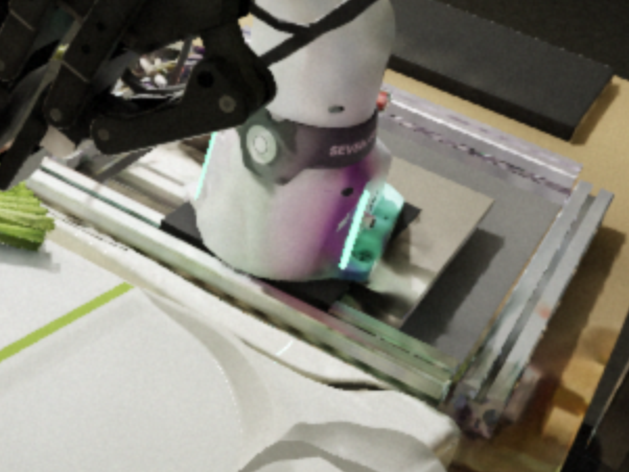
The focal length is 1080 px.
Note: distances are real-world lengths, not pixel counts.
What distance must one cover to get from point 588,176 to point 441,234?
33.9 centimetres

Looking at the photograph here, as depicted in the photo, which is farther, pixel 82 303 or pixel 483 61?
pixel 483 61

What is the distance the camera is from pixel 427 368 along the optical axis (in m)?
0.86

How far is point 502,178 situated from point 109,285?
2.096 ft

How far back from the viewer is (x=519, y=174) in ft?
4.04

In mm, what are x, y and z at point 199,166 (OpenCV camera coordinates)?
(-110, -67, 1040)

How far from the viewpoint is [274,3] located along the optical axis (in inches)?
31.94

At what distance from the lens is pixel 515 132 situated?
4.450 feet

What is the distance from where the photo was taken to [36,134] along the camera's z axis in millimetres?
365

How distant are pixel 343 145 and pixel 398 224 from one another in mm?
185

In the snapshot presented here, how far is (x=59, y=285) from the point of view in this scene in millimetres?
697

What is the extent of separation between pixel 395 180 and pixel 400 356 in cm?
28.2

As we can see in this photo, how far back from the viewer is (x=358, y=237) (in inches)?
38.30

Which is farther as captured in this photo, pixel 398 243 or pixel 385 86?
pixel 385 86

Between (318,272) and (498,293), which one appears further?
(498,293)

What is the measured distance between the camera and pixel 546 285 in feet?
3.38

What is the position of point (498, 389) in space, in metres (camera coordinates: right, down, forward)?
(0.145, 0.121, 0.862)

